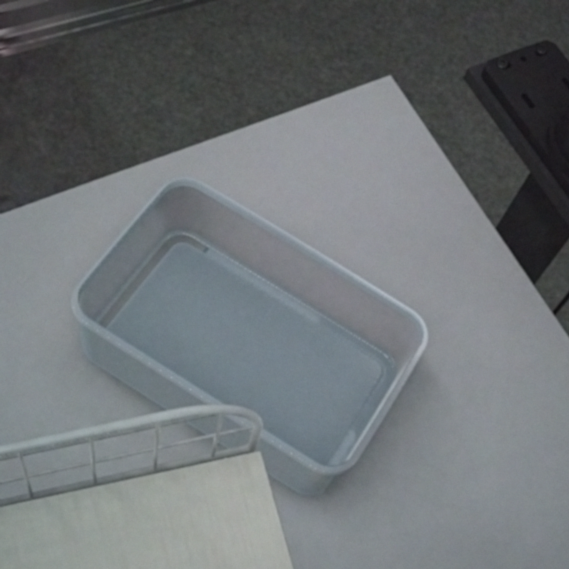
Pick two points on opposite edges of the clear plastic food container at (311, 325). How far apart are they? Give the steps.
Physical span ≈ 19.8 cm
Edge pixels: (108, 246), (383, 418)
Span in the image = √((383 − 108)² + (418 − 246)²) = 324 px
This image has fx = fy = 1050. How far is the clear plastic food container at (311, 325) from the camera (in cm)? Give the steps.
Depth = focal length × physical span ÷ span in the image = 1050 × 19.8 ÷ 324 = 64.2 cm
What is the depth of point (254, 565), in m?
0.415
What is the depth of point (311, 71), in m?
1.608
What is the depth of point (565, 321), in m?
1.491
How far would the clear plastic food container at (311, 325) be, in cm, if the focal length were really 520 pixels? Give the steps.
Depth = focal length × physical span ÷ span in the image = 520 × 19.8 ÷ 324 = 31.8 cm
